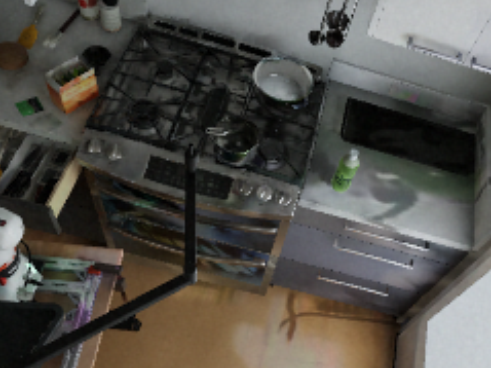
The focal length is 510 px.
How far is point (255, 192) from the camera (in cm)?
178.9
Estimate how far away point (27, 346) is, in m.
1.396
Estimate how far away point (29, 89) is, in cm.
180.8
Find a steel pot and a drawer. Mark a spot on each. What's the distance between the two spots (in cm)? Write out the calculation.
Steel pot: at (280, 85), depth ≈ 201.3 cm
Drawer: at (348, 262), depth ≈ 220.5 cm
Difference across the image ≈ 76.0 cm
Depth difference = 220.5 - 201.3 = 19.2 cm
Distance = √(difference across the image² + depth difference²) = √(76.0² + 19.2²) = 78.4 cm
